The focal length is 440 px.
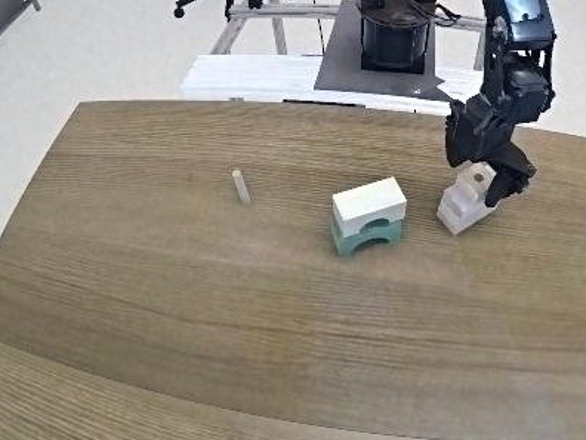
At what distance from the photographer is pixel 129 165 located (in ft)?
1.764

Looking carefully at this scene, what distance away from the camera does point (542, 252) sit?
1.306ft

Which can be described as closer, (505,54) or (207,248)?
(505,54)

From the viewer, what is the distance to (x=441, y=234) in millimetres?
426

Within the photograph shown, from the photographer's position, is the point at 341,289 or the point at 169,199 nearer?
the point at 341,289

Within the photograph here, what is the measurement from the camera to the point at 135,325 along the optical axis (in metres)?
0.415

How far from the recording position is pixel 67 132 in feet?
1.963

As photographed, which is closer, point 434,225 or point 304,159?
point 434,225

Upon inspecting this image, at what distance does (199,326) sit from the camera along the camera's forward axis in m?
0.406

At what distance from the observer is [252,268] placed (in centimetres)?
43.3

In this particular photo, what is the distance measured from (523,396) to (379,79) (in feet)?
1.393

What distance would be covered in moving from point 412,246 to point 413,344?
0.100 m

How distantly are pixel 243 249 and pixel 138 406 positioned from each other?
0.749ft

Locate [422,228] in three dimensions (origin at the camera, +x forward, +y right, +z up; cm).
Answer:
(43.2, 13.0, -0.9)

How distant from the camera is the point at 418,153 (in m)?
0.487

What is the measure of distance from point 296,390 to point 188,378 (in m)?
0.100

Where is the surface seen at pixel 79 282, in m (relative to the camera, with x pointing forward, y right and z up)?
(0.451, -0.239, -0.067)

